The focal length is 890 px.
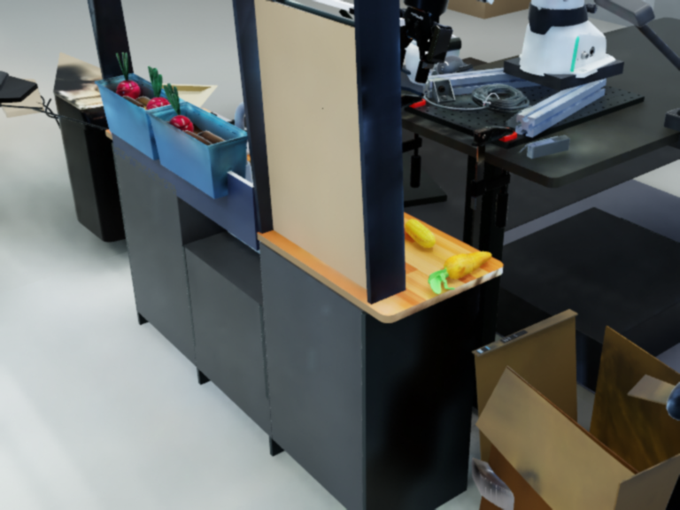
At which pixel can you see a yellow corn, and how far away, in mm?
(413,228), 1683 mm

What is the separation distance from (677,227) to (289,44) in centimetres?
189.3

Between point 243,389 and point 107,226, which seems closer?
point 243,389

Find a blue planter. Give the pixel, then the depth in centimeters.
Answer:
(223,152), 173.0 centimeters

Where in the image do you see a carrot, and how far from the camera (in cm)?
(460, 269), 154.8 cm

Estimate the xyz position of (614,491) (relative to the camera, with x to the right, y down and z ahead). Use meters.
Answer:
(0.454, 0.391, 1.469)

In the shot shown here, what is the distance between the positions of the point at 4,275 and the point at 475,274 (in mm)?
1711

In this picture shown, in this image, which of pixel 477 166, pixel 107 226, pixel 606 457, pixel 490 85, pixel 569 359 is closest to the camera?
pixel 606 457

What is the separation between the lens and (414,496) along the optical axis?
5.893ft

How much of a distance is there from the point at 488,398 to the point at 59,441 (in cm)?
100.2

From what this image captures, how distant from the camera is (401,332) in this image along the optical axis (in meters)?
1.575

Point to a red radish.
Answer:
(126, 88)

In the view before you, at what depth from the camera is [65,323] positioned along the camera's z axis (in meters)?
2.495

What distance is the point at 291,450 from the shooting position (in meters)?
1.909

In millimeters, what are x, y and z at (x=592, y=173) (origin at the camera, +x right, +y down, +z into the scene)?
(478, -155, 1682)

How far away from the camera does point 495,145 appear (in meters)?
1.764

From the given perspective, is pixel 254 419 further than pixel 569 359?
Yes

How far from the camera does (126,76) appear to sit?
2.057m

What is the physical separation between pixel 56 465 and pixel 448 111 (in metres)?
1.171

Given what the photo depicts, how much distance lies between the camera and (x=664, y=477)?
1.457 metres

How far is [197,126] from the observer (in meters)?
1.905
